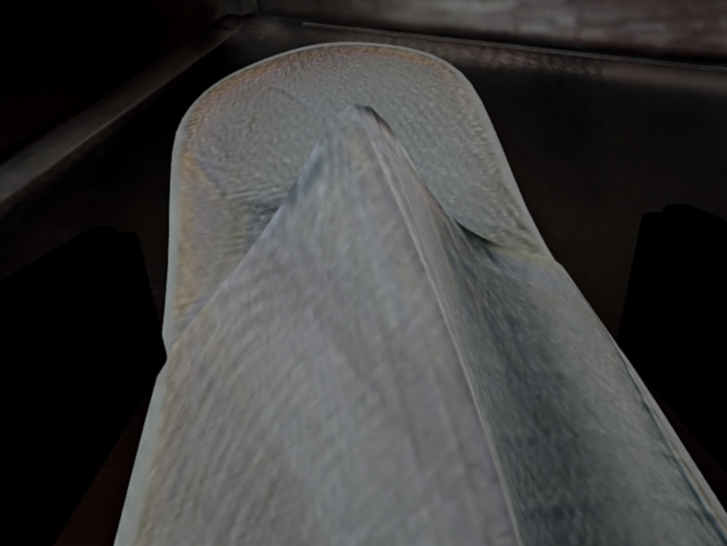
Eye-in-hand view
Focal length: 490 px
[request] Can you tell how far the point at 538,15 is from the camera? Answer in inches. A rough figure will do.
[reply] 10 in.
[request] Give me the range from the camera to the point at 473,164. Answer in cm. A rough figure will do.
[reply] 16 cm.
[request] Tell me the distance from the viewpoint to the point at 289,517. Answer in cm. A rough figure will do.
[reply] 7 cm.
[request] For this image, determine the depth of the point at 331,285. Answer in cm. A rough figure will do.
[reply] 7 cm.
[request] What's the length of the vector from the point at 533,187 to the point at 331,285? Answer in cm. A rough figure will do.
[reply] 13 cm.
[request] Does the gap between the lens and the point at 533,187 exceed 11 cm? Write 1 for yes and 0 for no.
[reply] 1
